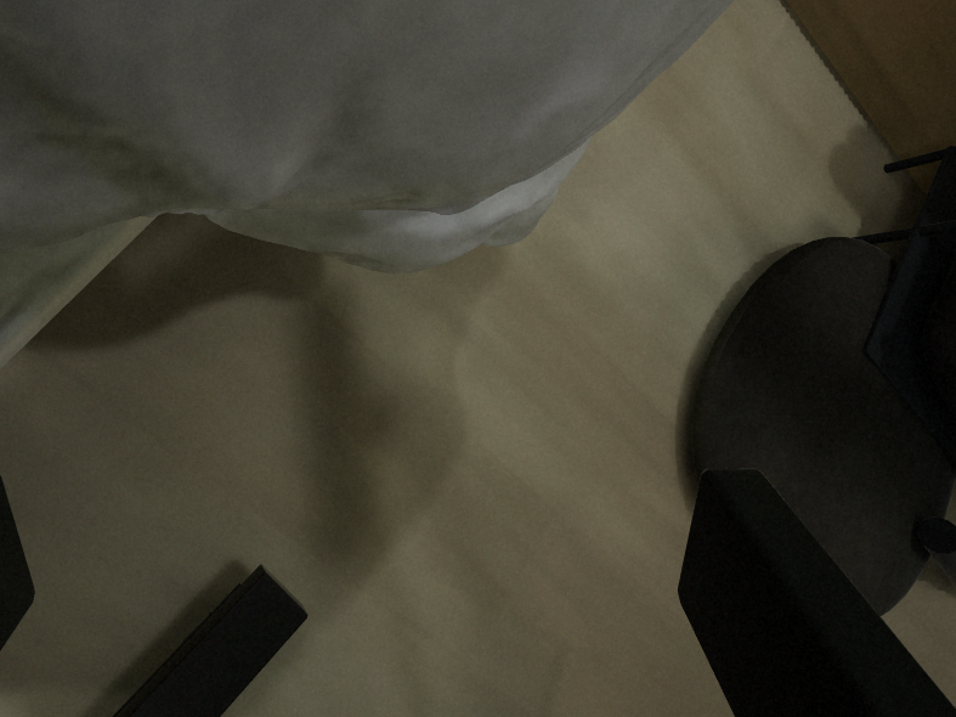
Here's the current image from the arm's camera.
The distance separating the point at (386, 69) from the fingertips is 60 mm.
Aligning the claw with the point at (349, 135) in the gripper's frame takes 3 mm to the left and 45 mm up.
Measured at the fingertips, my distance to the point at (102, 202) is 54 mm.
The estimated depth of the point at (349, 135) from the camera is 106 mm.
